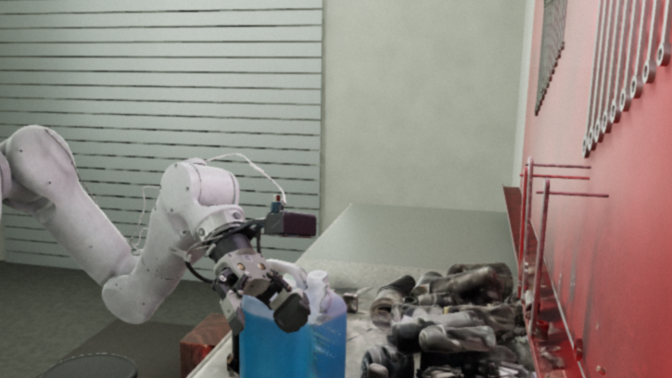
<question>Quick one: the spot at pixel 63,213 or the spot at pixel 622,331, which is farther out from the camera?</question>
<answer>spot at pixel 63,213</answer>
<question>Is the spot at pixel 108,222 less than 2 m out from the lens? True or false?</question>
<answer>True</answer>
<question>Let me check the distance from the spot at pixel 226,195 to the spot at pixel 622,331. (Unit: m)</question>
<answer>0.567</answer>
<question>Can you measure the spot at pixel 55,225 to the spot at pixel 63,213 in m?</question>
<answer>0.027</answer>
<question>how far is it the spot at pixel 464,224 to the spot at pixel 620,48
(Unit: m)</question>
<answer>1.675</answer>
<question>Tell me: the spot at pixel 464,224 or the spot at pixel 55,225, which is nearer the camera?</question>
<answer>spot at pixel 55,225</answer>
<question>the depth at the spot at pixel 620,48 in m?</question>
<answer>0.942</answer>
